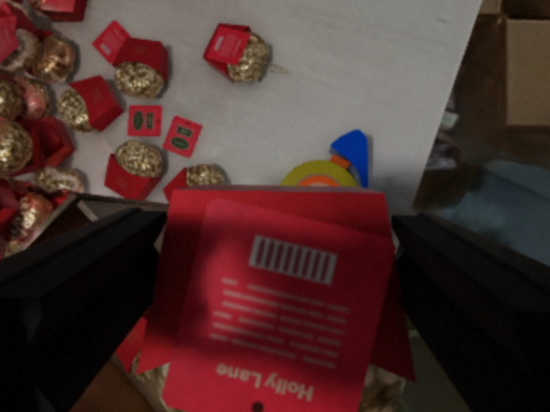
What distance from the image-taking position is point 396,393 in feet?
0.320

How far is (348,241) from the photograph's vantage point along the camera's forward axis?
3.44 inches

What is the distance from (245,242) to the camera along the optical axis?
88mm

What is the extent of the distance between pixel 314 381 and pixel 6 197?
54.7 cm

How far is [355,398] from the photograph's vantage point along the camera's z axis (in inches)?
3.43

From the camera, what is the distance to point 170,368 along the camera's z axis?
88 mm

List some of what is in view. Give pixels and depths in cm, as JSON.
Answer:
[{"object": "tag", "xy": [179, 128], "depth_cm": 53.5}]

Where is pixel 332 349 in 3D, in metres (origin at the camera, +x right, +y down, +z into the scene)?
(0.015, 0.037, 0.087)

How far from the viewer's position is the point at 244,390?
0.088 metres

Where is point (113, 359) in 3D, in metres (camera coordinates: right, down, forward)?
(-0.258, 0.246, 0.536)

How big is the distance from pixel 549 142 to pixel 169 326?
117.3cm

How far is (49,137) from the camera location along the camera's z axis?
20.75 inches

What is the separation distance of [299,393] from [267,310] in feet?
0.075

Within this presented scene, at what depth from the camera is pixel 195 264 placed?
0.088 meters

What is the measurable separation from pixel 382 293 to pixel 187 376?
55 mm

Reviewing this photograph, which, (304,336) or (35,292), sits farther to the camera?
(304,336)
